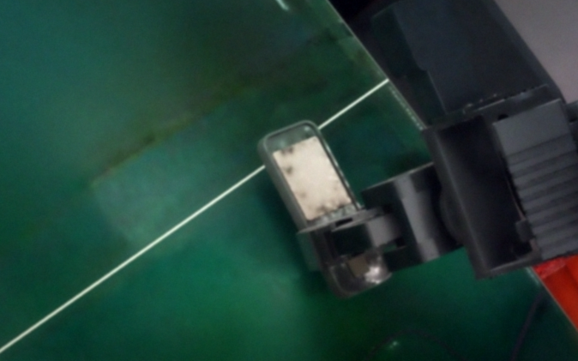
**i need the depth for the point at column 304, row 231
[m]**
1.49

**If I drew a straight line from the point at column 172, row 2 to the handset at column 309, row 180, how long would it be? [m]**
0.16

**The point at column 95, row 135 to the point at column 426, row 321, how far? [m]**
0.26

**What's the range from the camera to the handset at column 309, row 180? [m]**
1.53

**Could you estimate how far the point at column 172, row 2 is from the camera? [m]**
1.59

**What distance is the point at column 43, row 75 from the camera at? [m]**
1.51

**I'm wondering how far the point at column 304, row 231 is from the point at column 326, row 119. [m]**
0.14

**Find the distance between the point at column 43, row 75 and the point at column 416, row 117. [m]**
0.29

